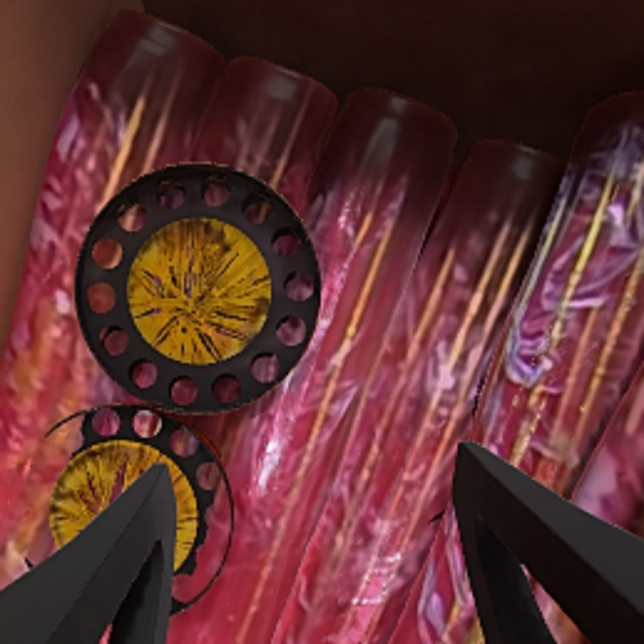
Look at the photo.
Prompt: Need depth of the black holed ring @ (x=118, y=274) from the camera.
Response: 40.4cm

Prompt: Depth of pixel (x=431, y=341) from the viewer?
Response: 42.0cm

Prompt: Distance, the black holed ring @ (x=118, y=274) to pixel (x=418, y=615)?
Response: 29.8cm

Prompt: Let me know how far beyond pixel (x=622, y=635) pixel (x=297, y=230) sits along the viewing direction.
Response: 34.7cm

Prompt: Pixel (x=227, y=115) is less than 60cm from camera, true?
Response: yes

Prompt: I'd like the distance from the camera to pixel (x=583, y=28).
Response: 39.4cm

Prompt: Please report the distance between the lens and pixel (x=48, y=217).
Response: 40.8cm

